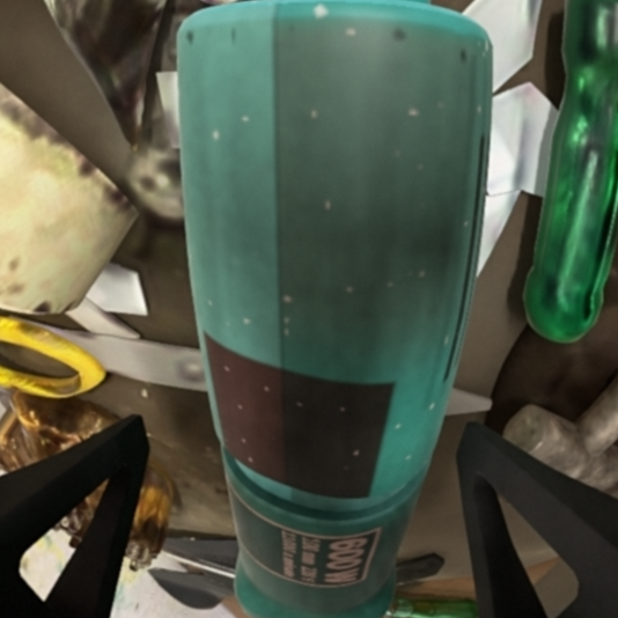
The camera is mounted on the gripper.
Does the green screwdriver at 597,111 fall at a range of less than 4 cm from the camera? True or false? False.
How much depth separates the spot at pixel 413,428 from the yellow scissors at 97,350? 8.4 cm.
Any idea how far the spot at pixel 221,229 is from the yellow scissors at 97,350? 13.1 cm.
What's the spatial distance between the green screwdriver at 597,111 and the spot at pixel 463,369? 10.7 cm.
i need the depth for the spot at pixel 221,229 6.2 cm.
